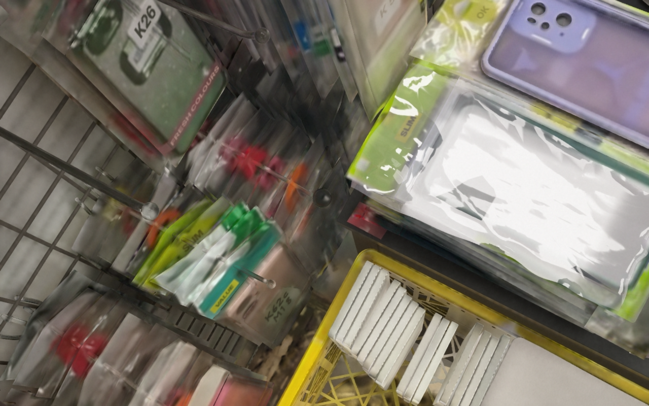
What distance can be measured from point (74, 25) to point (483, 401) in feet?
1.406

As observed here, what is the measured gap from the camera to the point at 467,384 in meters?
0.556

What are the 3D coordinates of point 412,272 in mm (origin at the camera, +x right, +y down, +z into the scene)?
(80, 64, 621)

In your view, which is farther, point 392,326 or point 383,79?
point 392,326

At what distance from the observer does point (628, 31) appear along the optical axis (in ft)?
1.581

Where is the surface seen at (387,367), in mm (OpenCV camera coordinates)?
(52, 136, 565)

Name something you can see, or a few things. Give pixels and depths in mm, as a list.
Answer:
- wire display rack (85, 195): 611 mm
- flat rectangular package (438, 162): 490 mm
- standing white slab (411, 390): 555 mm
- hanging pack (136, 51): 450 mm

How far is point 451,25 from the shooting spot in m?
0.504

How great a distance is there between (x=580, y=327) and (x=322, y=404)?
275mm

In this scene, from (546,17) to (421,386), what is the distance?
302 millimetres

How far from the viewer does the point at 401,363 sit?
2.235 feet

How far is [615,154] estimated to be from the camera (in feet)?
1.562

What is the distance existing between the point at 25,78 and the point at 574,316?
0.438 m

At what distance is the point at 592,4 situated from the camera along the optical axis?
0.488 m

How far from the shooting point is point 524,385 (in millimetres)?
575

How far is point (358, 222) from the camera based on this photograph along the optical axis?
2.018 ft

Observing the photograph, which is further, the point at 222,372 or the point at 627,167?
the point at 222,372
